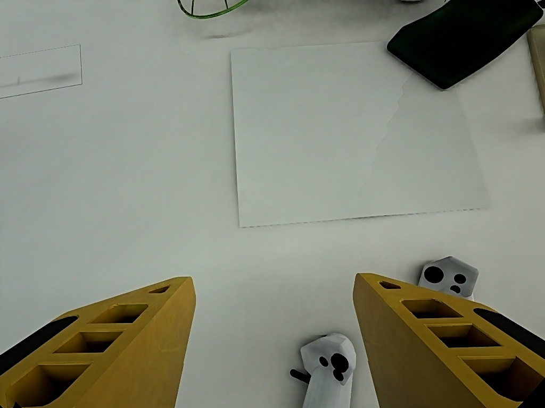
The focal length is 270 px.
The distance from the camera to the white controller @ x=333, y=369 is 24.0 centimeters.
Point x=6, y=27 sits 36.9 centimeters from the camera.
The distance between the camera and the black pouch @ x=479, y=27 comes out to 32.8 centimeters.
